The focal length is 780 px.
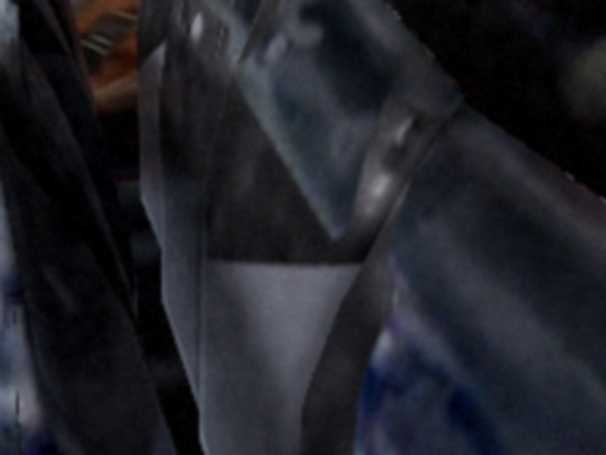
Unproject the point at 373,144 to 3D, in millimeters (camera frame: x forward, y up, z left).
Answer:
(162, 17, -14)

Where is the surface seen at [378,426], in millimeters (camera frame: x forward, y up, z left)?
(143, -36, -14)

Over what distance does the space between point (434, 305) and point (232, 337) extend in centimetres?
9.5

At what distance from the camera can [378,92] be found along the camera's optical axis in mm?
165

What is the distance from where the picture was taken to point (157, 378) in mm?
329

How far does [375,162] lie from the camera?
160 mm

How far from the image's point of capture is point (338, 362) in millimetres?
159

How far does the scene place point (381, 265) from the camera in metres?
0.153

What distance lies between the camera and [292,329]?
0.571ft

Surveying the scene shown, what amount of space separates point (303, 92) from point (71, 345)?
9.4 cm

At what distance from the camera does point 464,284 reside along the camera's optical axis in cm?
13.3

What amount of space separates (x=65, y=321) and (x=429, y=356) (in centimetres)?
6.1

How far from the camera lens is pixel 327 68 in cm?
18.3

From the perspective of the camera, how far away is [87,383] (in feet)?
0.375

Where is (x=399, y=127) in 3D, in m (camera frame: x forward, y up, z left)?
(0.157, 0.020, -0.019)
